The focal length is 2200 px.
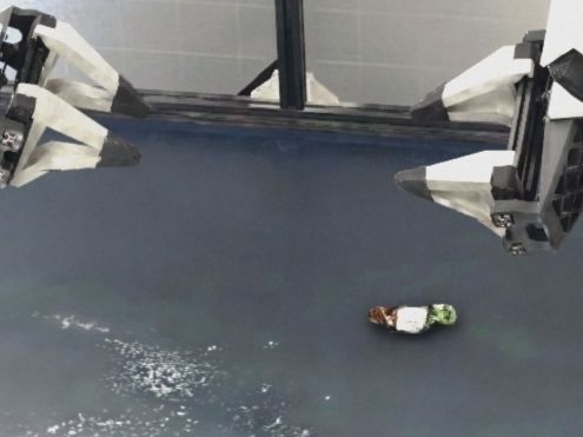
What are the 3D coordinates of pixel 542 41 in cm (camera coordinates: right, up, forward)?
(16.2, 11.4, 142.4)

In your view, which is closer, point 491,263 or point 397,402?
point 397,402

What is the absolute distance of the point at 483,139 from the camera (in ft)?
5.92

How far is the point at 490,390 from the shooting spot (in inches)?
60.86

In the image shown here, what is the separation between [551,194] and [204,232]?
0.44 meters

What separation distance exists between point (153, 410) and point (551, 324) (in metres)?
0.30

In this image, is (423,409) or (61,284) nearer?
(423,409)

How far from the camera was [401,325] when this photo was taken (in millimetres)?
1598

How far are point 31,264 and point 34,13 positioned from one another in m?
0.27

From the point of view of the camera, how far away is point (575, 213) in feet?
4.54

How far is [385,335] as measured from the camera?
1.60 metres

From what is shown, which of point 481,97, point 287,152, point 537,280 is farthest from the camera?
point 287,152

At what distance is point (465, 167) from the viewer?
1.38 m

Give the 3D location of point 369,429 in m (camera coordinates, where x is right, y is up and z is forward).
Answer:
(0.054, -0.145, 1.517)

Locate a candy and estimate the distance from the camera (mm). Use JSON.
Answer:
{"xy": [412, 319], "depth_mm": 1596}

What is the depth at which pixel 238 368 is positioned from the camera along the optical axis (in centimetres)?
157.9

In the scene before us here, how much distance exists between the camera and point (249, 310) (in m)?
1.64

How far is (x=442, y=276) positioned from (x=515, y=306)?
6.6cm
